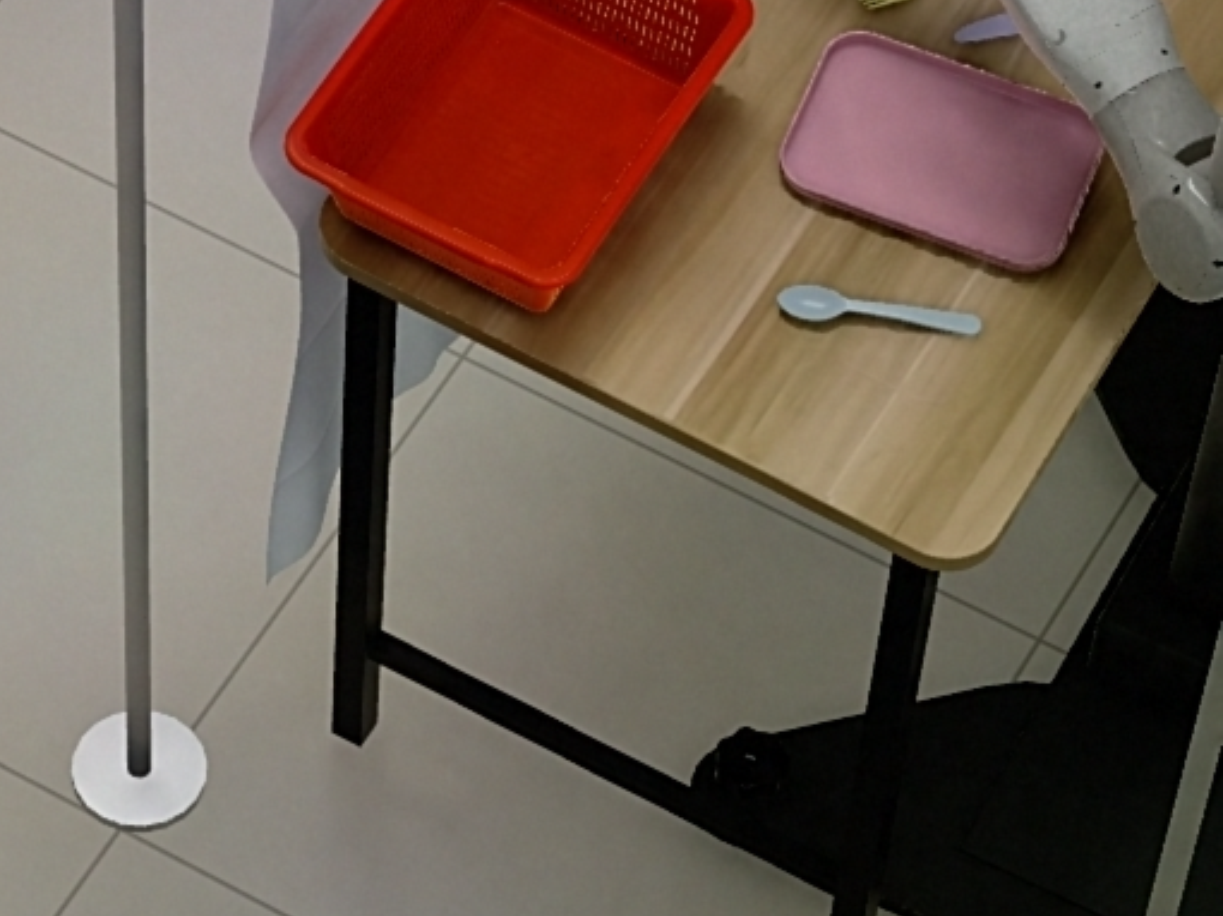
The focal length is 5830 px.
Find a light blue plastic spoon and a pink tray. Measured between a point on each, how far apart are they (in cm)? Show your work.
Light blue plastic spoon: at (804, 303), depth ≈ 454.1 cm
Pink tray: at (965, 133), depth ≈ 464.2 cm
Gap in the image plane ≈ 19.3 cm
Depth gap = 464.2 − 454.1 = 10.1 cm
Straight-line distance = √(gap in the image plane² + depth gap²) = √(19.3² + 10.1²) = 21.8 cm
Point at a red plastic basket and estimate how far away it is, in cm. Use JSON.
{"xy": [504, 101], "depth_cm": 465.5}
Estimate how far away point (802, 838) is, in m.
5.057
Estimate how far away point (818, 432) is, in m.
4.471
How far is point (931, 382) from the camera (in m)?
4.501
